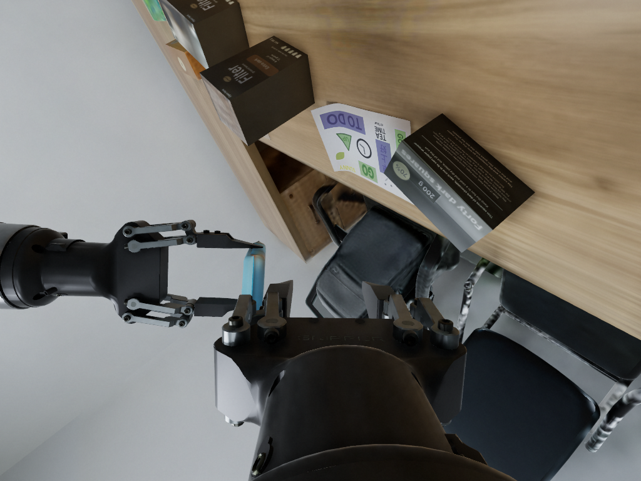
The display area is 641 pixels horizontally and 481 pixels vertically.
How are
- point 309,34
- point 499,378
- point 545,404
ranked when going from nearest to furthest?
point 309,34, point 545,404, point 499,378

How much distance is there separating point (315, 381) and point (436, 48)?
0.351 m

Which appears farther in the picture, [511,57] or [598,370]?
[598,370]

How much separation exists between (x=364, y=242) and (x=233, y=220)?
0.846m

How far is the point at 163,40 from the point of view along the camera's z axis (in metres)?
1.132

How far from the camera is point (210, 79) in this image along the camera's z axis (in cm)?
49.5

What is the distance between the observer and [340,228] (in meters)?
1.461

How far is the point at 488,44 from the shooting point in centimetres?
28.0

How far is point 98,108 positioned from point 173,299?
50.83 inches

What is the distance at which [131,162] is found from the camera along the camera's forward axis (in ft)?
4.542

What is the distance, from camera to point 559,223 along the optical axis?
1.099 ft

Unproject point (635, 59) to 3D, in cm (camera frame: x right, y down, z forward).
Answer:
(20.7, -11.9, 21.3)

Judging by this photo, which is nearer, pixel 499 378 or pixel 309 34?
pixel 309 34

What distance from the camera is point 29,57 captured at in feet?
3.535

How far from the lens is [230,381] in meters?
0.110

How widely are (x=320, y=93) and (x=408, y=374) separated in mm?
533

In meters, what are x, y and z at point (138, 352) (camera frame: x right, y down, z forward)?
(-1.020, 0.627, 1.822)

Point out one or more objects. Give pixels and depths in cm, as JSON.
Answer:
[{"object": "upright box", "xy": [256, 103], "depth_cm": 49.8}]
